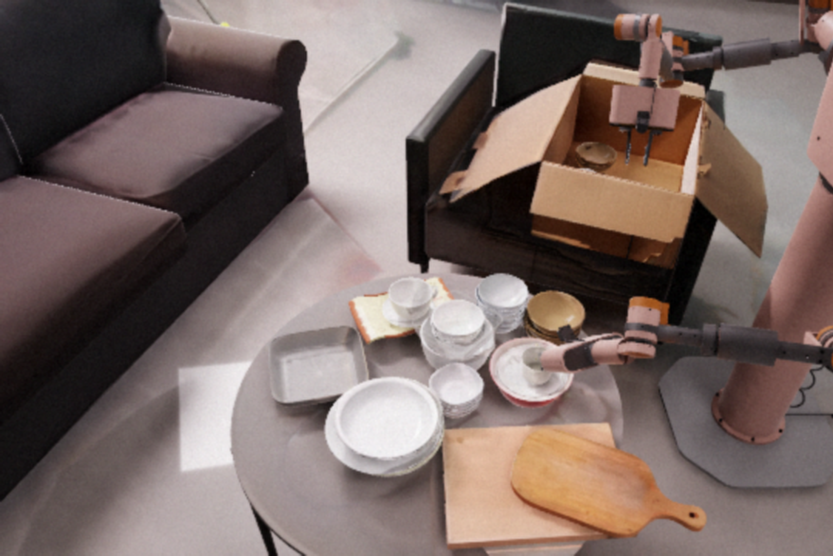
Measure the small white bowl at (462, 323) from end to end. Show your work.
Actual size ~ 11.2 cm
Edge pixels: (431, 318), (483, 318)
Size in the image = 483 - 431 = 52 px
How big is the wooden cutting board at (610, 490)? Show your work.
Actual size ~ 36.1 cm
Edge pixels: (513, 458), (706, 523)
Size in the image = sqrt((706 - 513)**2 + (523 - 458)**2) = 204 px
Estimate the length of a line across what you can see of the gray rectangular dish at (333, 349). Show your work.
Actual size ~ 20.0 cm
Edge pixels: (270, 374), (365, 358)
Size in the image = sqrt((365 - 270)**2 + (374 - 358)**2) = 96 px
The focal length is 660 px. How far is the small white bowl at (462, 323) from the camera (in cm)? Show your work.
Depth = focal length * actual size / size in the image = 660 * 11.2 / 52 = 142.2 cm
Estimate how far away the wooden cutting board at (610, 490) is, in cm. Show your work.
Depth = focal length * actual size / size in the image = 660 * 36.1 / 204 = 116.8 cm
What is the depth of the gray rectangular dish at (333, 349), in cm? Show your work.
Depth = focal length * actual size / size in the image = 660 * 20.0 / 96 = 137.5 cm
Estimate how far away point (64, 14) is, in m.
2.034
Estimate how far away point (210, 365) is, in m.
1.999
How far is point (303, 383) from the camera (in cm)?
140.4
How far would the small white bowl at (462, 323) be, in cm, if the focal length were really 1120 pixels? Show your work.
Depth = focal length * actual size / size in the image = 1120 * 11.2 / 52 = 241.2 cm
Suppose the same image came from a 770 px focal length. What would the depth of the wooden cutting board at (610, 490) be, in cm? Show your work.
Depth = focal length * actual size / size in the image = 770 * 36.1 / 204 = 136.3 cm
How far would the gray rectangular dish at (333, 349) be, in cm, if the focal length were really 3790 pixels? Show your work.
Depth = focal length * actual size / size in the image = 3790 * 20.0 / 96 = 789.6 cm
